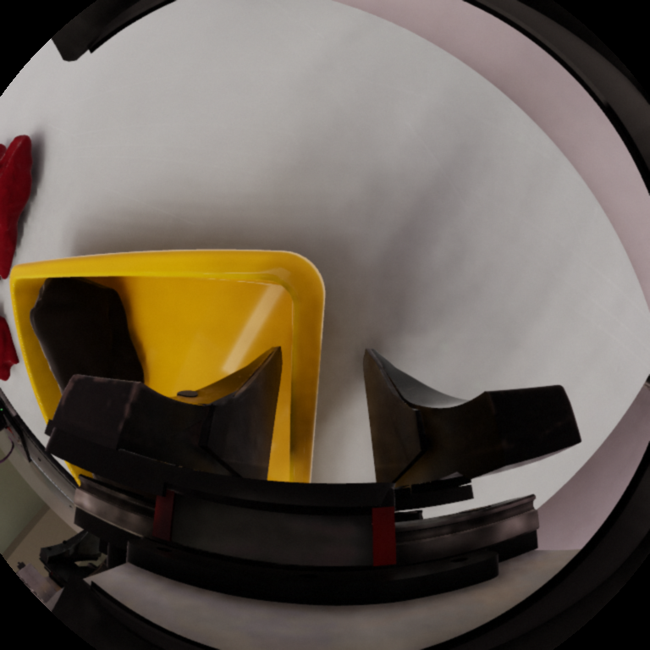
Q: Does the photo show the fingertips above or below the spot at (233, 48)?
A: below
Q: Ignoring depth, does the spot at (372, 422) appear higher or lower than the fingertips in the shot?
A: lower
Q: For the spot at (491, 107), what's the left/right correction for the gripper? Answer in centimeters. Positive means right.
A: +11.2
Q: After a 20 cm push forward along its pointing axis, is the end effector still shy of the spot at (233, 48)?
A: no
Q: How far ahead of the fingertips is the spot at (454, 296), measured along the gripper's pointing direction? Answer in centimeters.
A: 3.2
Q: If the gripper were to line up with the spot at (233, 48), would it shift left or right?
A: left
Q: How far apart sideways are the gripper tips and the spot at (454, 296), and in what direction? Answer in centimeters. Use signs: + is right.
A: +8.2
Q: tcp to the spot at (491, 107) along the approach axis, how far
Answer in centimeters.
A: 10.6
